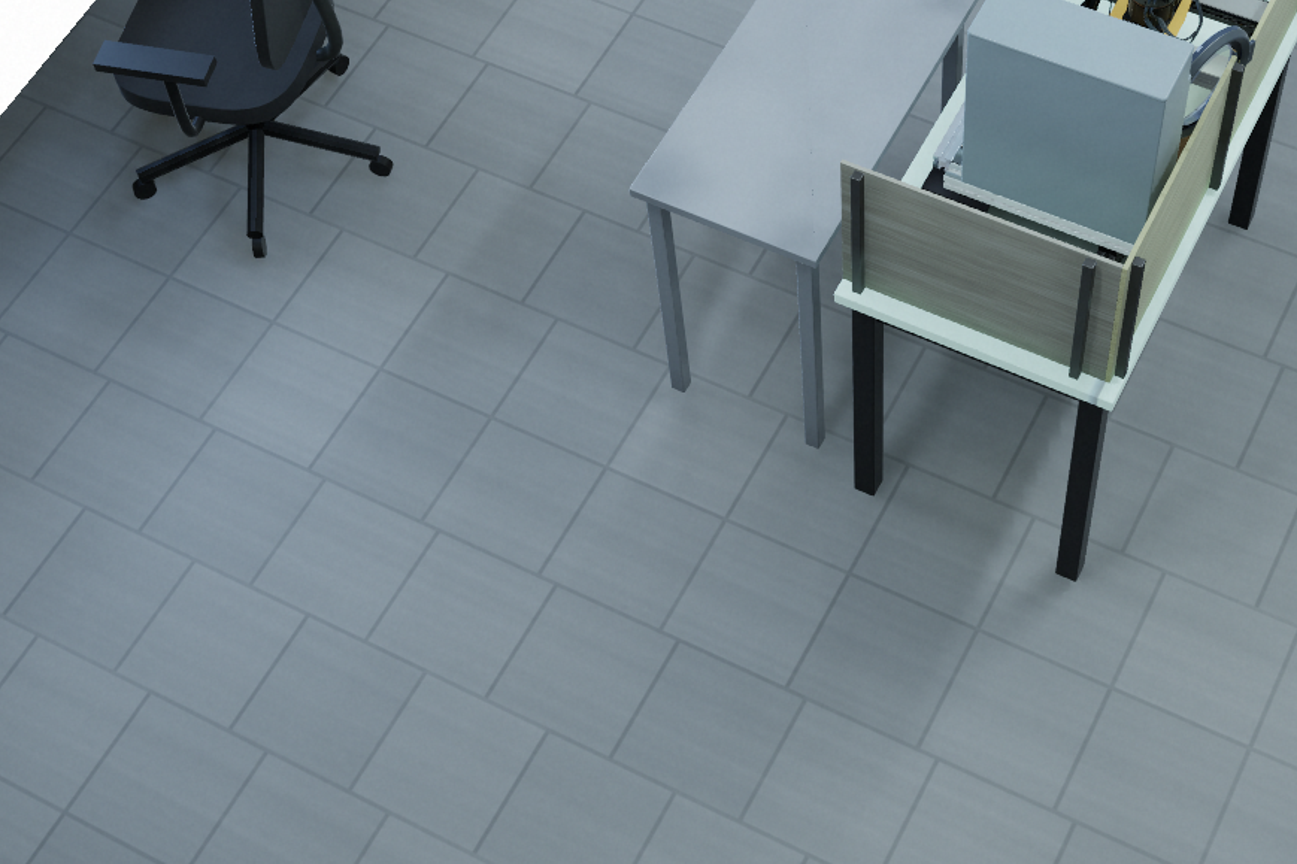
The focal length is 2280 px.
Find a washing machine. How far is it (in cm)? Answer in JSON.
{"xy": [1035, 79], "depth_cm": 407.4}
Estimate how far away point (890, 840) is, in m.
4.609
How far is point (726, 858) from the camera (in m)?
4.607
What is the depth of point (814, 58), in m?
4.795
